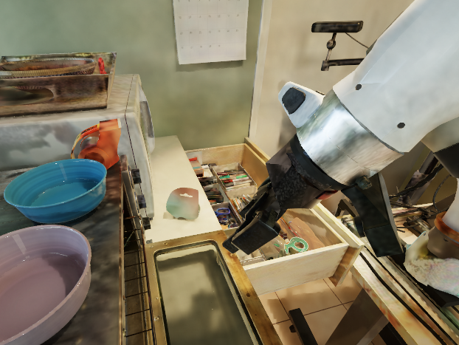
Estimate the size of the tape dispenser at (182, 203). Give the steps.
Physical size: about 9.4 cm
Edges: (166, 203), (199, 203)
Apparent size = 199 - 166 = 33 px
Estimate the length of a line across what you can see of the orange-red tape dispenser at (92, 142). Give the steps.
Physical size: about 6.5 cm
Edges: (74, 141), (117, 144)
Apparent size = sqrt((117 - 74)^2 + (144 - 141)^2) = 43 px
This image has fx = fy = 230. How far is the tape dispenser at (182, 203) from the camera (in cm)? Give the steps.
Distance = focal length * physical size / apparent size = 230 * 9.4 / 33 = 65.5 cm
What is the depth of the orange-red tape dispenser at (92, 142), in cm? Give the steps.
Distance = focal length * physical size / apparent size = 230 * 6.5 / 43 = 34.8 cm
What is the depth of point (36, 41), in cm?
84.9
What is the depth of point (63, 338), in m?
0.184
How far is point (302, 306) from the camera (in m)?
1.433
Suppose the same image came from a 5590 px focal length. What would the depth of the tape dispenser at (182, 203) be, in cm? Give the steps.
Distance = focal length * physical size / apparent size = 5590 * 9.4 / 33 = 1592.3 cm
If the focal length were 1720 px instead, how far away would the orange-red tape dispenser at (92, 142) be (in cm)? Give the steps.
Distance = focal length * physical size / apparent size = 1720 * 6.5 / 43 = 260.0 cm
